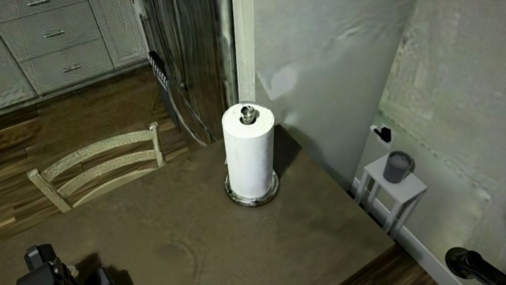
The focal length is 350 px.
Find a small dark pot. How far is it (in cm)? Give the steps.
Location: (401, 163)
Opposite edges: (386, 180), (405, 152)
Size in pixels = sqrt((405 - 386)^2 + (180 - 152)^2) = 34 px
Actual size ≈ 15.3 cm
Distance = focal length * actual size / size in pixels = 350 * 15.3 / 34 = 157.5 cm
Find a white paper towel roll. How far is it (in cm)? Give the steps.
Location: (255, 144)
Opposite edges: (225, 149), (273, 149)
Size in pixels = 273 - 225 = 48 px
Actual size ≈ 13.4 cm
Distance = focal length * actual size / size in pixels = 350 * 13.4 / 48 = 97.7 cm
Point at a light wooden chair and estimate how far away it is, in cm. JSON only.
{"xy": [60, 199], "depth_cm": 125.2}
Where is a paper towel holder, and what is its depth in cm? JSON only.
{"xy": [243, 201], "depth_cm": 109.4}
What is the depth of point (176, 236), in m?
1.042
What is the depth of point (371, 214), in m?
2.100
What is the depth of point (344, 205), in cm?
110.0
